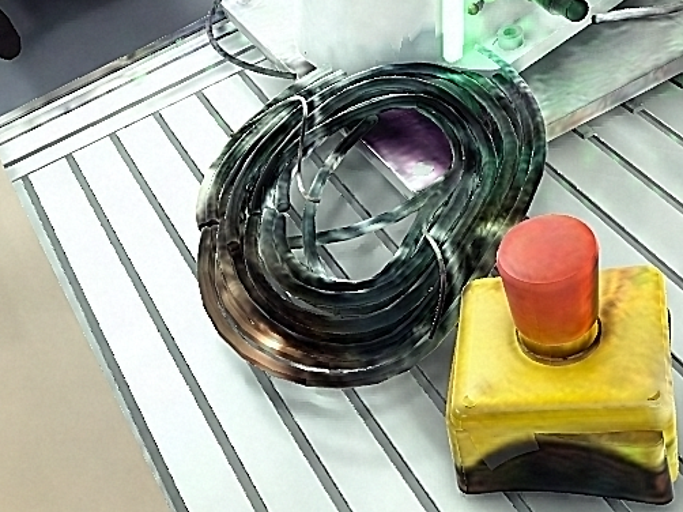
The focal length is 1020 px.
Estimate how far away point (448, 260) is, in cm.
44.9
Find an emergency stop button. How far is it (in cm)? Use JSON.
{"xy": [589, 384], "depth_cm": 36.8}
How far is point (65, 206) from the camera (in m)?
0.599
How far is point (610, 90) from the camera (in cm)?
51.8
